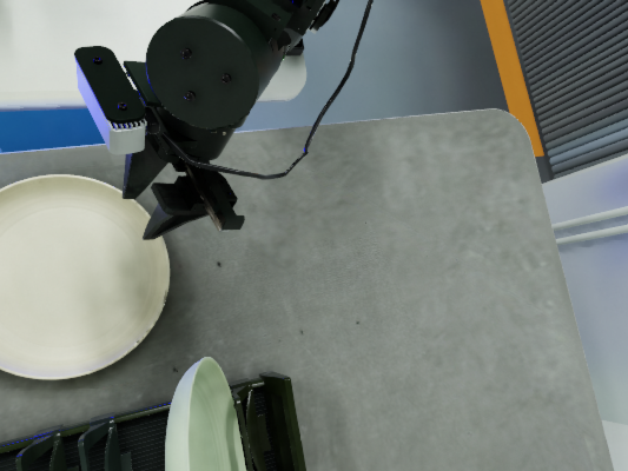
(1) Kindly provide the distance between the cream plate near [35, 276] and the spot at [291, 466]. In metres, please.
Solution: 0.321
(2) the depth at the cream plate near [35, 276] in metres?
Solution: 0.507
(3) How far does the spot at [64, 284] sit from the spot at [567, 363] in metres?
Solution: 0.646
